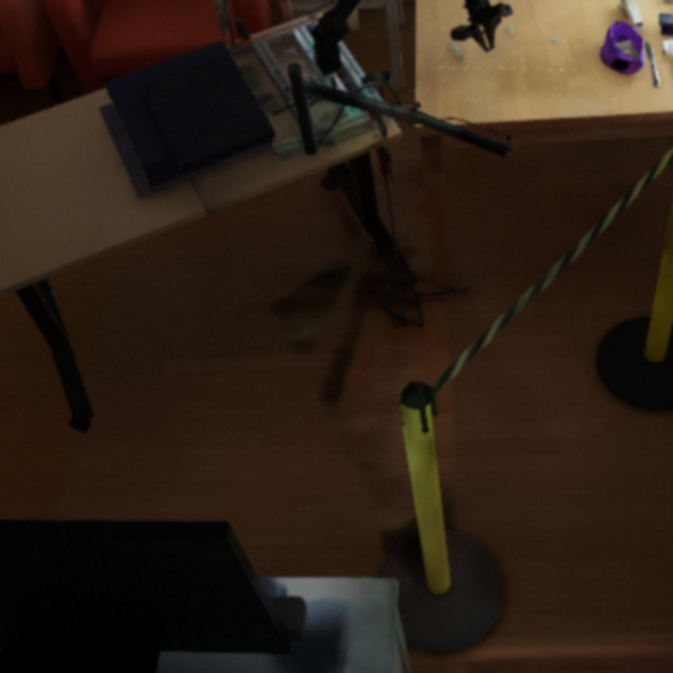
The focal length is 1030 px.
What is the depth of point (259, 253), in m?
3.651
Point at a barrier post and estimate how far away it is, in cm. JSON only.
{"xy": [445, 571], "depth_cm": 270.2}
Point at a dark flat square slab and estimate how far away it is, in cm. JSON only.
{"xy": [214, 101], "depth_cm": 279.0}
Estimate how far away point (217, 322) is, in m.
3.490
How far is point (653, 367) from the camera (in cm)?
315.9
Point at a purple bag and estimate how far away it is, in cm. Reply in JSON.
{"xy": [614, 54], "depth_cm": 292.2}
